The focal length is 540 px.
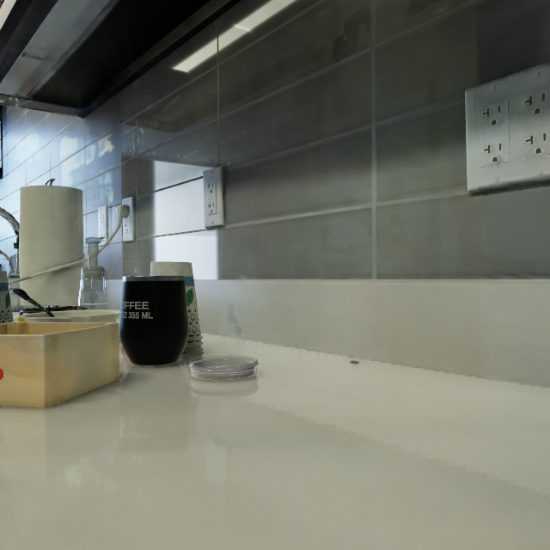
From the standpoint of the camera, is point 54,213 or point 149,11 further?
point 54,213

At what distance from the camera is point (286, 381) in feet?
1.906

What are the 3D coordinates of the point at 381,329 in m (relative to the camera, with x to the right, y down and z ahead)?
(0.138, 0.071, 0.703)

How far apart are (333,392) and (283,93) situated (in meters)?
0.545

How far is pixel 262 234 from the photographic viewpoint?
36.63 inches

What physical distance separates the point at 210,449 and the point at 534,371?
1.164 feet

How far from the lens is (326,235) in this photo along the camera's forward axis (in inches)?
31.51

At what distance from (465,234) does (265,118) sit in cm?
44.5

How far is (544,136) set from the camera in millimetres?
533

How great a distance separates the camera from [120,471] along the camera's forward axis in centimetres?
31.8

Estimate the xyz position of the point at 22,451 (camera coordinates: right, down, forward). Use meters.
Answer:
(-0.167, 0.117, 0.357)

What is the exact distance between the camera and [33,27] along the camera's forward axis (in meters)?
1.143

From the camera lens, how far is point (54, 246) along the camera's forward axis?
1.254 meters

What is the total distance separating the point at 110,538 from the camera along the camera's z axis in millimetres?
237

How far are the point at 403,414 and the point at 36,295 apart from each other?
104.7 cm

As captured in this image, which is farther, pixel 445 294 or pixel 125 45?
pixel 125 45

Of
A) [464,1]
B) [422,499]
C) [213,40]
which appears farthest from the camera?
[213,40]
